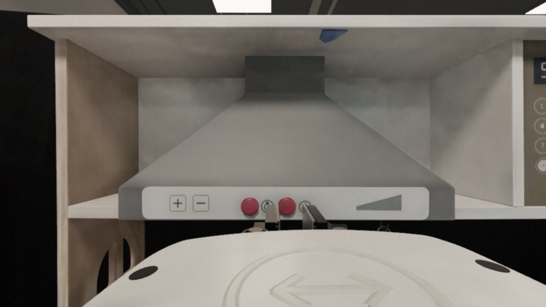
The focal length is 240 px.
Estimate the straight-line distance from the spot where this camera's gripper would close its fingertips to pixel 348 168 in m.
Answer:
0.07

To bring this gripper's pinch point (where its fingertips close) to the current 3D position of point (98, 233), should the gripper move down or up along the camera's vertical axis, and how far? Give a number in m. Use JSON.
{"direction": "down", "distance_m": 0.023}

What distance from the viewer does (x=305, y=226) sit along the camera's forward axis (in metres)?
0.14

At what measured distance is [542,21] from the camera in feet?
0.54

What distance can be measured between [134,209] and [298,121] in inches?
5.62

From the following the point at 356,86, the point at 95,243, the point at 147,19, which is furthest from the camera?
the point at 356,86

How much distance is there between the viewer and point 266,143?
191mm

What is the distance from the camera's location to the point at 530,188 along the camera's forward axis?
18.1cm

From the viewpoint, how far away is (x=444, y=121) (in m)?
0.25

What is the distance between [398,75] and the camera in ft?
0.88

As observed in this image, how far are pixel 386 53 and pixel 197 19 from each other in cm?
15.6

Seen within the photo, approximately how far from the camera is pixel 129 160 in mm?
257

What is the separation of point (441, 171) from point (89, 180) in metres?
0.34

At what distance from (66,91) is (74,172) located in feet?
0.20

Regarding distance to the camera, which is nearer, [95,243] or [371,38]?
[371,38]

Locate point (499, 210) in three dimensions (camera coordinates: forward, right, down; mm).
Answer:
(179, 169, 43)

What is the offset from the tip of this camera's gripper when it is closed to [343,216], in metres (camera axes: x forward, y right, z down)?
(0.023, 0.040, -0.002)

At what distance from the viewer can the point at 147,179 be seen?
178 mm

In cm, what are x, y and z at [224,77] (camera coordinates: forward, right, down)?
(27.1, -5.5, -8.7)

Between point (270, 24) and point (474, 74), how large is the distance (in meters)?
0.19

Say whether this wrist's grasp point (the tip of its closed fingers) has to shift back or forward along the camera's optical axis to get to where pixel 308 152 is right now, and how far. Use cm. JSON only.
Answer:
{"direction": "forward", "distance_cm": 3.5}

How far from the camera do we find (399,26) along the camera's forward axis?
0.540ft

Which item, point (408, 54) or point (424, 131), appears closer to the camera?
point (408, 54)

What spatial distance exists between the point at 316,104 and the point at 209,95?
0.13 metres

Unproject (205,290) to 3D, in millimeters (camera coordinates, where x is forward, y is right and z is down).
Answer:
(45, -13, 26)

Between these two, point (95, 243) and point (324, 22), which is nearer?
point (324, 22)

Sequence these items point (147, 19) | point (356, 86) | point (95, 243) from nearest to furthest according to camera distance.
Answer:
1. point (147, 19)
2. point (95, 243)
3. point (356, 86)
